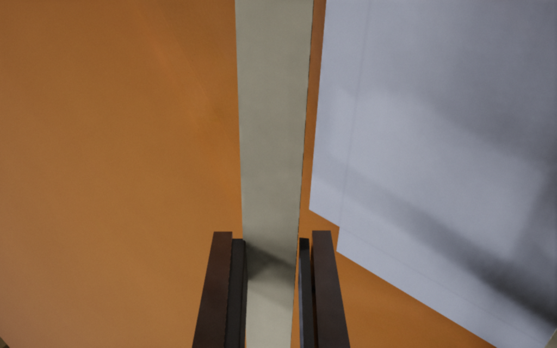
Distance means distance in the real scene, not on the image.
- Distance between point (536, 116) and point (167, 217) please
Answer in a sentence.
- They're about 8.1 inches apart.
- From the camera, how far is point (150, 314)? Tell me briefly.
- Somewhere near 16.0 inches.
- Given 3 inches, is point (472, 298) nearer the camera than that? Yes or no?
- No.
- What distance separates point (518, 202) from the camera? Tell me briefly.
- 5.8 inches, roughly.
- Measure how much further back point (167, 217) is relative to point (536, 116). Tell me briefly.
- Just about 6.6 inches.
